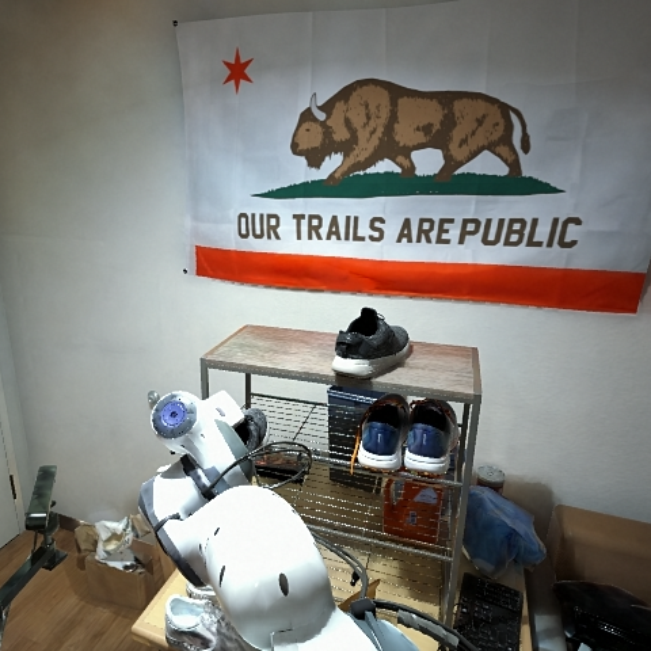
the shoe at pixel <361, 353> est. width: 0.12m
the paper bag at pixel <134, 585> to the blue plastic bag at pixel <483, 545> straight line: 1.46m
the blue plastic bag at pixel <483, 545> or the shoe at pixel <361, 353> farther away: the blue plastic bag
